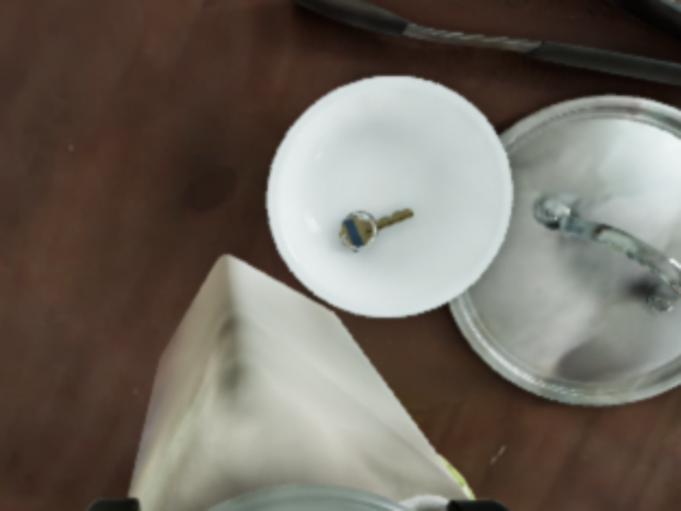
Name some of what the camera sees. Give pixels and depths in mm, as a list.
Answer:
- brass key (364,235): 315 mm
- white bowl (455,205): 319 mm
- steel pot lid (651,298): 355 mm

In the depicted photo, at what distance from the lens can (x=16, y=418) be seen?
296 millimetres

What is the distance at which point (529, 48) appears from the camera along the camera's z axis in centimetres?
30.6

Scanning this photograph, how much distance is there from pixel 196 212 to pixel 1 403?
188 mm

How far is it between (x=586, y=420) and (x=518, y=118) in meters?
0.20

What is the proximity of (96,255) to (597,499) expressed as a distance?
36.4cm

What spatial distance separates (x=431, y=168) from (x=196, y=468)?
276 mm

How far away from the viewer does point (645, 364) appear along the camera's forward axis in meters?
0.37

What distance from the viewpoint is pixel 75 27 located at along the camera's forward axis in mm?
256

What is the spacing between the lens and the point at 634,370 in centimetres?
37.2

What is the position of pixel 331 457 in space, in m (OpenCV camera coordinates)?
(-0.003, 0.026, 0.069)

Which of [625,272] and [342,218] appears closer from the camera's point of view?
[342,218]

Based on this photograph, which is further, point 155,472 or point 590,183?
point 590,183

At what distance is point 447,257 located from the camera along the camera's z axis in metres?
0.32

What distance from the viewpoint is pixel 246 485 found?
65 mm

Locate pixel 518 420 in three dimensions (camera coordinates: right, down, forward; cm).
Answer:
(10.4, 10.3, 37.0)

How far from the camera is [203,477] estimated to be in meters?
0.07

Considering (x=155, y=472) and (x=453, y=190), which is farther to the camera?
(x=453, y=190)
